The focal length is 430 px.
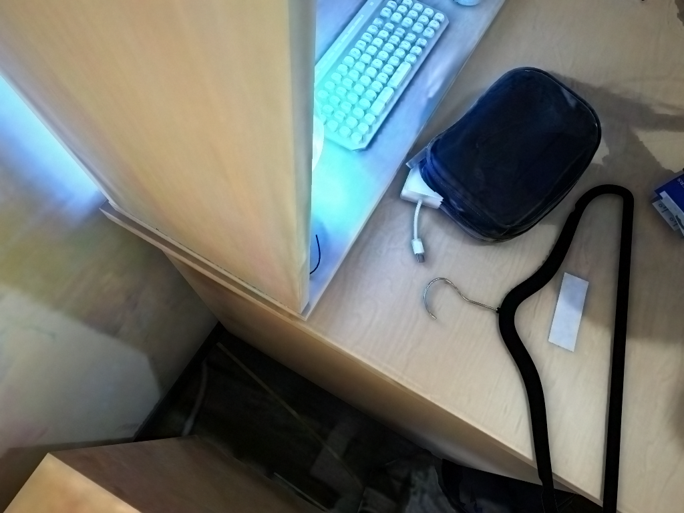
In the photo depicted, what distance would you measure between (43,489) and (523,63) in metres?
0.797

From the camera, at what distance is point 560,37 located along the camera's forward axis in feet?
2.200

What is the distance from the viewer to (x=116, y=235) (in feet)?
1.928

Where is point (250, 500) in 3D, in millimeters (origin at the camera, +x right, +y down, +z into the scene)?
(-153, 408, 725)

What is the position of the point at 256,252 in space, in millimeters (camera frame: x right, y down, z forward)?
(-69, -4, 350)

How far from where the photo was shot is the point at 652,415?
47.0 cm

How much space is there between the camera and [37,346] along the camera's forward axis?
0.559m

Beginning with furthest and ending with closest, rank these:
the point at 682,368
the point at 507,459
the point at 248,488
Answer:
the point at 248,488 > the point at 507,459 > the point at 682,368

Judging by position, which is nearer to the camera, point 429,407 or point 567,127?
point 567,127

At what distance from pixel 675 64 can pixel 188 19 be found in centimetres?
79.6

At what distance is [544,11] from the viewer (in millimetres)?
689

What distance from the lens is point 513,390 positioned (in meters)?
0.468

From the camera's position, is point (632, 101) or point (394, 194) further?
point (632, 101)

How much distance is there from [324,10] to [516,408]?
0.581 meters

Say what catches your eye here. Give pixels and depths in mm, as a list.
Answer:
- white rectangular strip (570, 310): 503 mm
- black clothes hanger (505, 320): 489 mm
- black bag (481, 172): 501 mm
- white adapter (411, 188): 518 mm

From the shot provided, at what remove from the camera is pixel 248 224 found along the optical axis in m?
0.303

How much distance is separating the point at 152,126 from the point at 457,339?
374mm

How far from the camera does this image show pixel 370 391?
2.483ft
